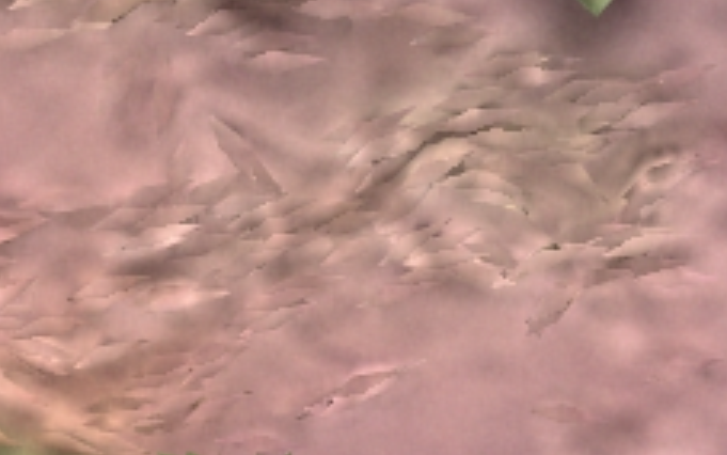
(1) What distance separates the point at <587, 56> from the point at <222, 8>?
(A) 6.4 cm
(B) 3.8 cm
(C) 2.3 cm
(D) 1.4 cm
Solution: B
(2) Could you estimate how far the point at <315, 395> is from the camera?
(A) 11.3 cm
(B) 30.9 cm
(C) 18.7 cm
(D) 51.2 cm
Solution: C
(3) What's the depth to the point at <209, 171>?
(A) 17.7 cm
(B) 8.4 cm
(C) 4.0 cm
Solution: A
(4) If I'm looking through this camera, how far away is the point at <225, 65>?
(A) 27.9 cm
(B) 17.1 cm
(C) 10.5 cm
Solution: B
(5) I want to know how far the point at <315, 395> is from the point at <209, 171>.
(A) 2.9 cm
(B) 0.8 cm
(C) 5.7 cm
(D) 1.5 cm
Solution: A
